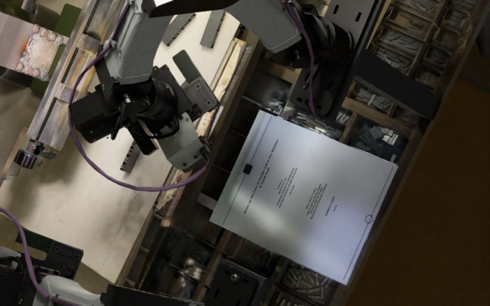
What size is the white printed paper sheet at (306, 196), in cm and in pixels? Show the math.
Real span ≈ 27.9 cm
Edge pixels: (234, 164), (371, 225)
Apparent span = √((371 − 234)² + (225 − 164)²) = 150 px
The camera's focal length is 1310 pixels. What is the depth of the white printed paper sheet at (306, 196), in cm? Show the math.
Distance = focal length × real span / apparent span = 1310 × 27.9 / 150 = 243.7 cm
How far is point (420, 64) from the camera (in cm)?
228.5
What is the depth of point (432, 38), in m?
2.302
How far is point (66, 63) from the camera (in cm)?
201.3
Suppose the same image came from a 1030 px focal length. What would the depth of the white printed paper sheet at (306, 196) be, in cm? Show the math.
Distance = focal length × real span / apparent span = 1030 × 27.9 / 150 = 191.6 cm
